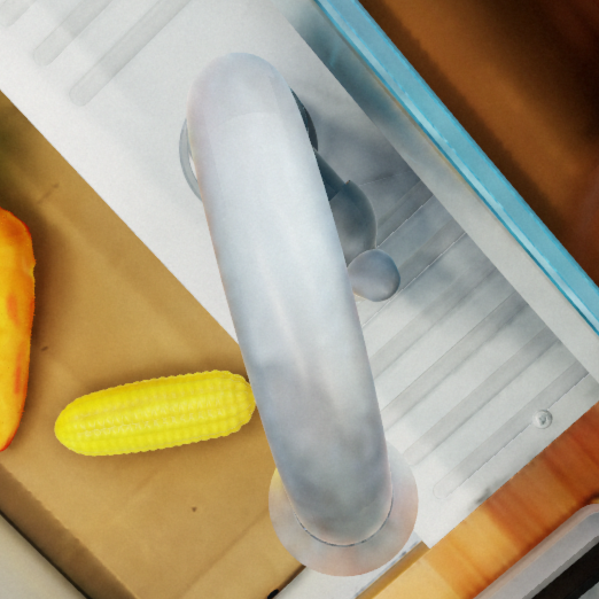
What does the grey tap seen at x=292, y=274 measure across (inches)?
0.8 inches
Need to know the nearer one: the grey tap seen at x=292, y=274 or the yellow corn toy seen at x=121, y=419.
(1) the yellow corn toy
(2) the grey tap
(2) the grey tap
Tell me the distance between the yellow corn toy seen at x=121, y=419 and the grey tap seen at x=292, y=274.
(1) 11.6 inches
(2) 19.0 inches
(1) 11.6 inches
